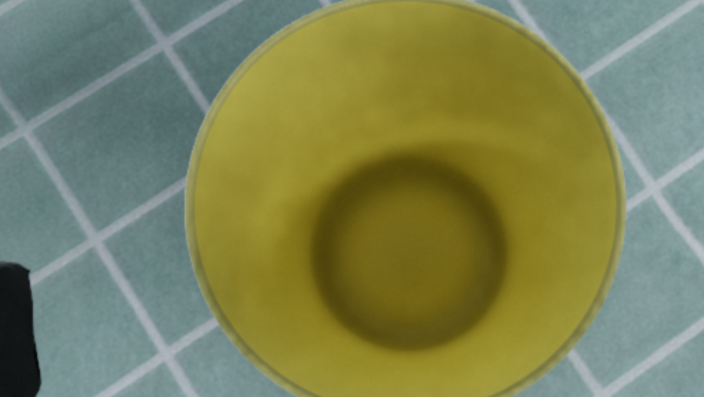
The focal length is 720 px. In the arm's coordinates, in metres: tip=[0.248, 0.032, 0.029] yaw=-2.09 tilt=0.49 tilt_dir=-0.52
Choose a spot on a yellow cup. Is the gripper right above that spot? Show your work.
Yellow cup: pixel (442, 283)
Going straight down, the gripper lands at: (403, 328)
Offset right in the picture: about 0.011 m
Offset up in the picture: about 0.012 m
Picture right, in the arm's axes = (cos(yaw), sin(yaw)) = (cos(-2.09), sin(-2.09)) = (-0.496, -0.868)
Picture up, in the arm's axes = (-sin(yaw), cos(yaw)) = (0.868, -0.496)
Move = offset right * picture right + offset up * picture up = 0.011 * (-0.496, -0.868) + 0.012 * (0.868, -0.496) = (0.005, -0.015) m
Target = tip + move = (0.248, 0.032) + (0.005, -0.015) = (0.253, 0.017) m
Length of the move = sqrt(0.005^2 + (-0.015)^2) = 0.016 m
Lined up (within 0.02 m)? 0.016 < 0.02, so yes
